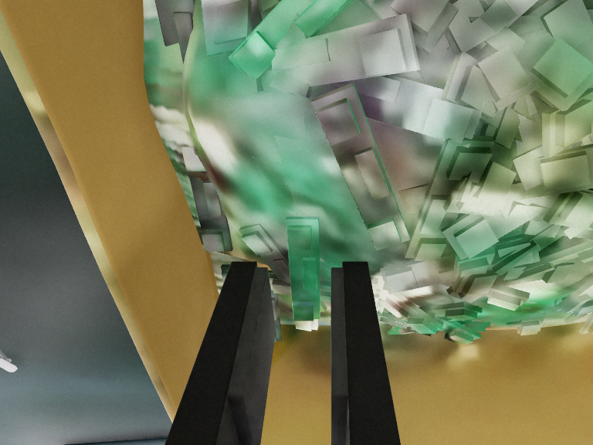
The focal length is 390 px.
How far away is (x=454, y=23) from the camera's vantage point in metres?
0.067

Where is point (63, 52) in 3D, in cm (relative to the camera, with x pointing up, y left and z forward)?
(3.3, 4.5, 8.0)

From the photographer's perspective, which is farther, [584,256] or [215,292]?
[215,292]

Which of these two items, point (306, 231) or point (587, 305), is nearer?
point (306, 231)

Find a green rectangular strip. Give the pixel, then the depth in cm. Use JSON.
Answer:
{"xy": [299, 253], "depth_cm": 11.0}

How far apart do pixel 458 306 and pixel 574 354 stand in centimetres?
9.1

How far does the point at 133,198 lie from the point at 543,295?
0.429 feet

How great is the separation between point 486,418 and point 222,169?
138mm

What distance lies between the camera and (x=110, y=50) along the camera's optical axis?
0.095 m

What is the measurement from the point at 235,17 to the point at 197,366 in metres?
0.069

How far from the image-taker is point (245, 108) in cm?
8.5

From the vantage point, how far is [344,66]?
7.2 centimetres

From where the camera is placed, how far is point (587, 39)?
66 mm

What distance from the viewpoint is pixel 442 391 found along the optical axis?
156 mm

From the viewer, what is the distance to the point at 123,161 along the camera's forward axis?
100 mm

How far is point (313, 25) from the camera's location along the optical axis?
0.074 meters

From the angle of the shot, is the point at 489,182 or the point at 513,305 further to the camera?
the point at 513,305

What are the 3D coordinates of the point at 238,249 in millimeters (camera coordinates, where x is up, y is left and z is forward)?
(-9, 19, 133)
